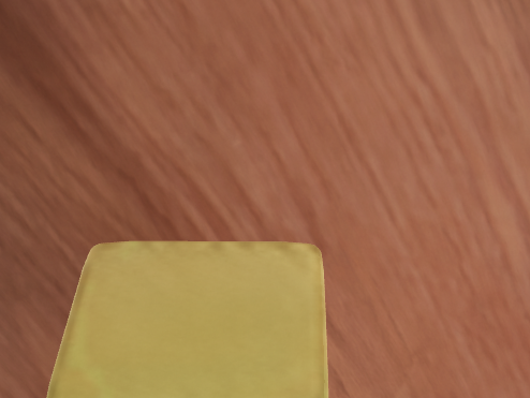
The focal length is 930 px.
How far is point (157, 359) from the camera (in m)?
0.098
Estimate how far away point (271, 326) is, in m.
0.102
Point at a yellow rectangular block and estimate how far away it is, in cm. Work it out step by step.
Location: (221, 325)
Edges: (48, 387), (328, 387)
Span in pixels = 328 - 48 = 280 px
Physical span: about 2.9 cm
Depth = focal length * physical span / span in pixels = 930 * 2.9 / 280 = 9.6 cm
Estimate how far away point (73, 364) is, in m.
0.097
